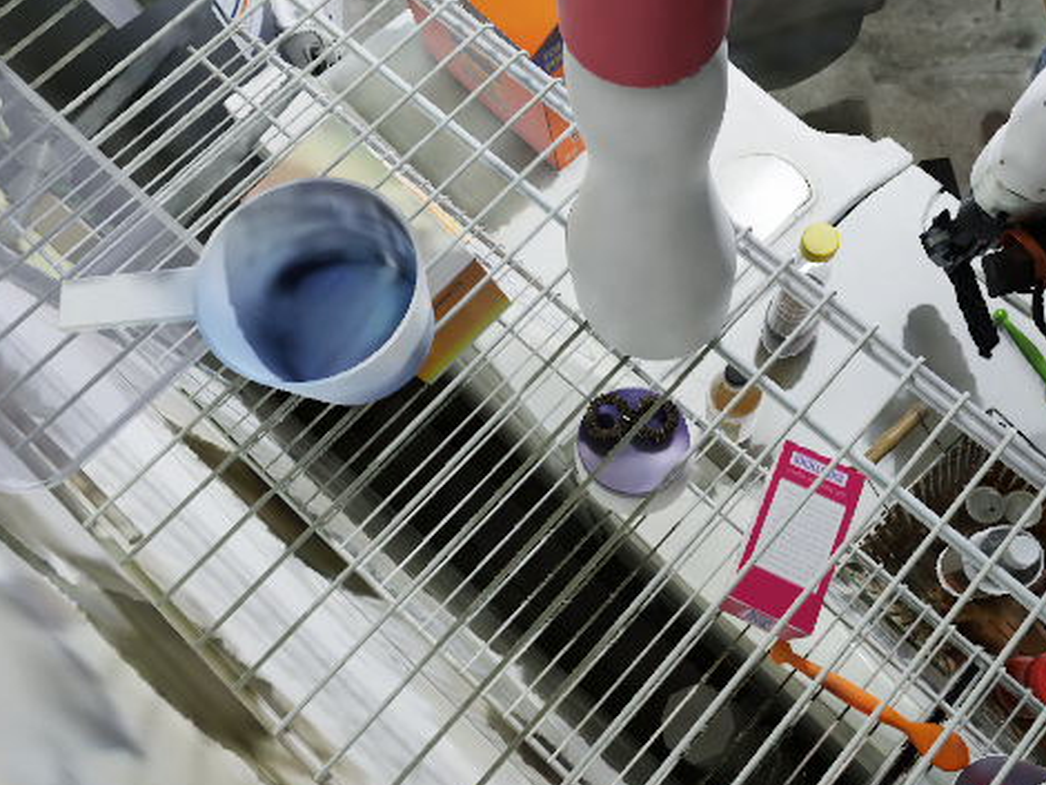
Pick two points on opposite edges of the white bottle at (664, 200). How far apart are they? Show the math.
Actual size: about 5.8 cm
Edges: (572, 203), (720, 199)
Size in the image = sqrt((720 - 572)^2 + (203 - 199)^2) = 148 px
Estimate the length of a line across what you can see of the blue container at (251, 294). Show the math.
Actual size: about 8.1 cm
Edges: (232, 368), (281, 182)
Size in the image = sqrt((281 - 232)^2 + (368 - 182)^2) = 192 px
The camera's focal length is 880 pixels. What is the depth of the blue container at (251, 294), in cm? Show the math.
Distance from the camera = focal length * actual size / size in the image = 880 * 8.1 / 192 = 37.1 cm
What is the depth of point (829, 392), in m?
1.117
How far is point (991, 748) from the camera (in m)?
0.705
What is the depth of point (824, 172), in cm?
120.4
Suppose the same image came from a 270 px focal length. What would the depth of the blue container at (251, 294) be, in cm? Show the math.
Distance from the camera = focal length * actual size / size in the image = 270 * 8.1 / 192 = 11.4 cm
